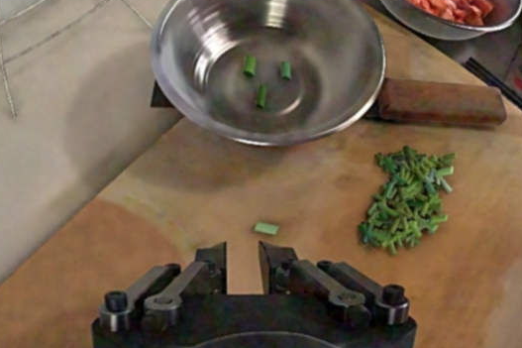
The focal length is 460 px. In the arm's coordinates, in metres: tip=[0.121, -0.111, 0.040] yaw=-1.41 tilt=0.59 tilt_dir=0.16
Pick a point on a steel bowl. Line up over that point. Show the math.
Steel bowl: pixel (317, 51)
Where the gripper would land: (239, 274)
Gap right in the image: about 0.069 m
Gap up in the image: about 0.177 m
Image right, in the arm's axes = (cos(yaw), sin(yaw)) = (cos(-1.41), sin(-1.41)) = (0.160, -0.987)
Image up, in the arm's axes = (-sin(yaw), cos(yaw)) = (0.987, 0.160)
Move = gap right * image right + gap up * image up = 0.069 * (0.160, -0.987) + 0.177 * (0.987, 0.160) = (0.186, -0.040) m
Goal = tip + move = (0.121, -0.111) + (0.186, -0.040) = (0.307, -0.151) m
Length of the move = sqrt(0.186^2 + (-0.040)^2) = 0.190 m
Lined up before the move (within 0.02 m)? 0.190 >= 0.02, so no
